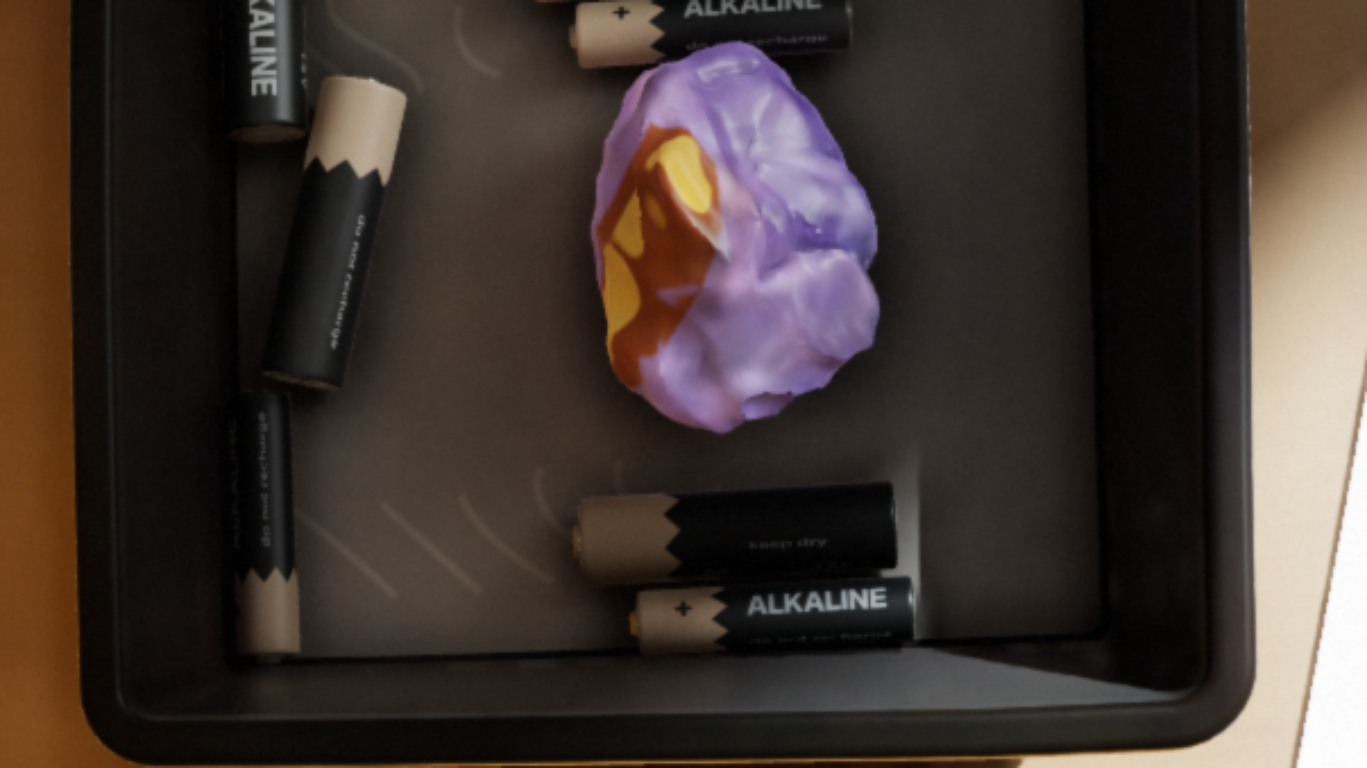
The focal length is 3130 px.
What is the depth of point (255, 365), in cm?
52.1
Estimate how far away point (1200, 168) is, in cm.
45.1
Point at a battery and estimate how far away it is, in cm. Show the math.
Location: (746, 542)
Endpoints: (574, 542), (897, 524)
Apparent size = sqrt((897 - 574)^2 + (542 - 524)^2) = 324 px
True size ≈ 5.0 cm
Distance from the camera = focal length * true size / apparent size = 3130 * 5.0 / 324 = 48.3 cm
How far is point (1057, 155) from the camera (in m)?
0.499
